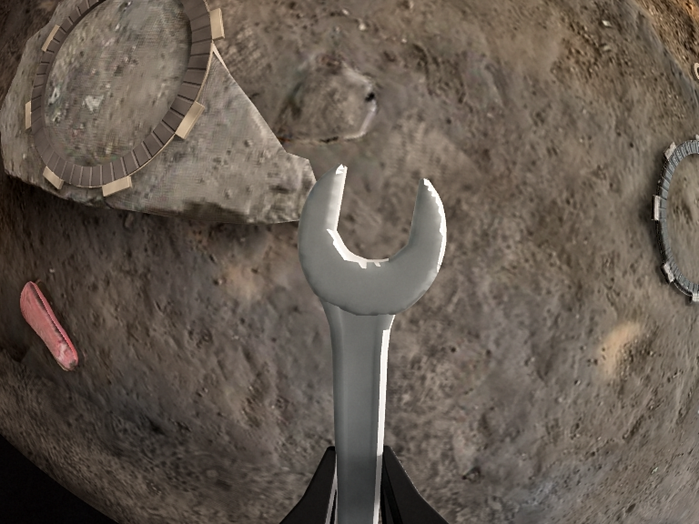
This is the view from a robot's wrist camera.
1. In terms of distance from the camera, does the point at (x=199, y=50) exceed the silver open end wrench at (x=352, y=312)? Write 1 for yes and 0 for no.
1
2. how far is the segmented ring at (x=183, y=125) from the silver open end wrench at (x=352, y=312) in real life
around 103 millimetres
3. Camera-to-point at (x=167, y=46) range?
around 126 millimetres
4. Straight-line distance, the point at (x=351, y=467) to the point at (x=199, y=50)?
around 175 millimetres
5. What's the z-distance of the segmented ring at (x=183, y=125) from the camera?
around 129 millimetres
